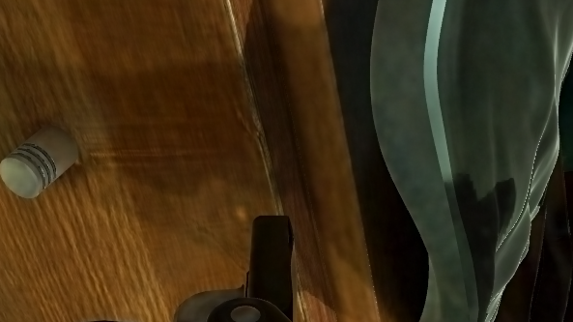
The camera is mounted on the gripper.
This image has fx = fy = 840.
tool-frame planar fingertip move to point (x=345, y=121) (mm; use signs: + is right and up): -15, 17
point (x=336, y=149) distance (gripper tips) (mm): 39
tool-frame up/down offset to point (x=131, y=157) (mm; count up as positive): 6
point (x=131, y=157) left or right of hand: left
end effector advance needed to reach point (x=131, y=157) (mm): 41
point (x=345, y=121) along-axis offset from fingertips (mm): 33
